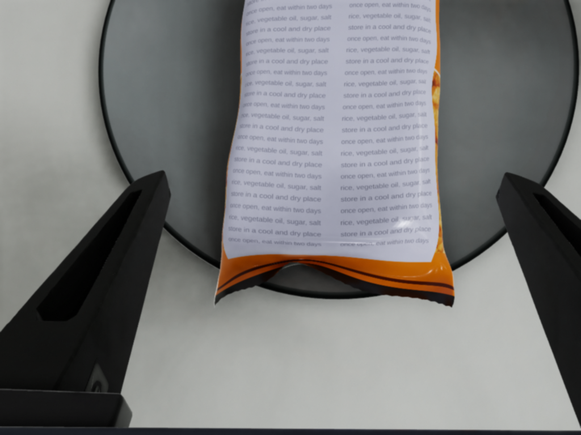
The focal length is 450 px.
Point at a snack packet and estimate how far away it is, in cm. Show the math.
Pixel: (306, 170)
Edges: (229, 153), (437, 153)
Apparent span = 437 - 229 = 208 px
Actual span ≈ 8.3 cm
Distance from the camera = focal length · actual span / apparent span = 450 · 8.3 / 208 = 18.0 cm
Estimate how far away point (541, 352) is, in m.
0.21
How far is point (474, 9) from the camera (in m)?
0.22
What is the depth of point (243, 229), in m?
0.17
